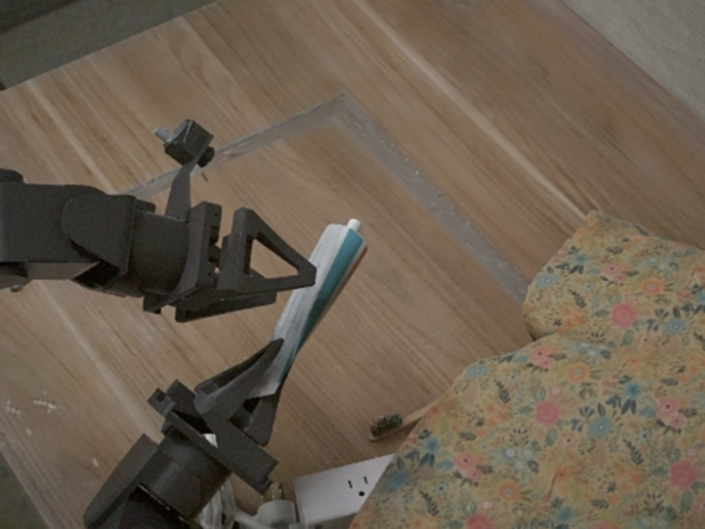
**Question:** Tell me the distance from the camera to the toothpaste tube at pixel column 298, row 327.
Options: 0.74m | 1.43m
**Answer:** 1.43m

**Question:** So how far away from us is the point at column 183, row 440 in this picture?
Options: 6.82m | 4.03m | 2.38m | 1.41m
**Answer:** 1.41m

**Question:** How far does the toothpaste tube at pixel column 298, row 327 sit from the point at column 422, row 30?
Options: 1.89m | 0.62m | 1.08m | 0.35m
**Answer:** 0.62m

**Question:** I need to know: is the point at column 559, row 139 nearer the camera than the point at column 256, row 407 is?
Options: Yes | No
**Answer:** No

